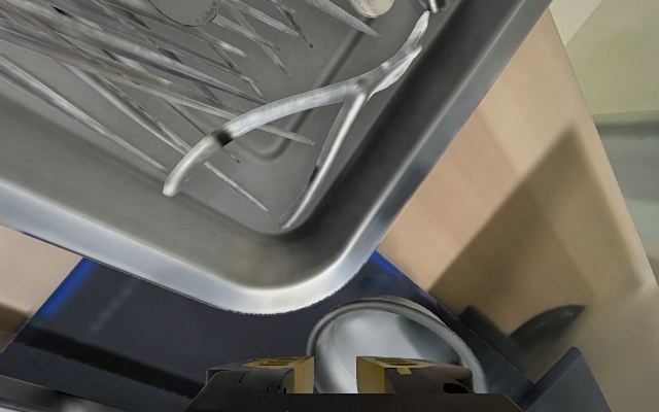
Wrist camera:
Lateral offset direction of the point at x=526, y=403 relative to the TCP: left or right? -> I'm going with right.
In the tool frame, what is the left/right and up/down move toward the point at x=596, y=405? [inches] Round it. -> It's 11 in to the right and 4 in down.
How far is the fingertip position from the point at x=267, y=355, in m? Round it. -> The gap is 0.04 m.
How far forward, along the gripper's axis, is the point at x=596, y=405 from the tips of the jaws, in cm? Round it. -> 14 cm in the pointing direction.
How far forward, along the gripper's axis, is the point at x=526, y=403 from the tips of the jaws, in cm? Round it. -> Looks like 10 cm.
